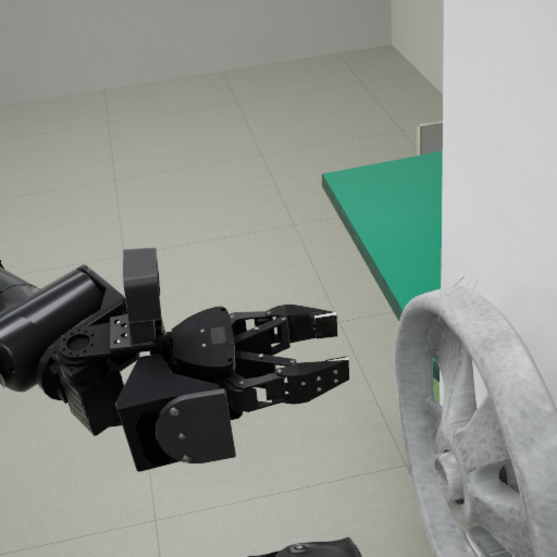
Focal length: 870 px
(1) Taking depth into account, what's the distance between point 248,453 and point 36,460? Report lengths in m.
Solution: 0.54 meters
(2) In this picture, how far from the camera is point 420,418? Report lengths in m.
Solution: 0.81 meters
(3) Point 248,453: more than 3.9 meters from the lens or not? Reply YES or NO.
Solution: NO
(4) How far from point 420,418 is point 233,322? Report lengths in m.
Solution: 0.20 meters
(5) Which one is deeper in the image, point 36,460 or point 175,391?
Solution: Point 36,460
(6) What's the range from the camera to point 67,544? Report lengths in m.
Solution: 1.95 meters
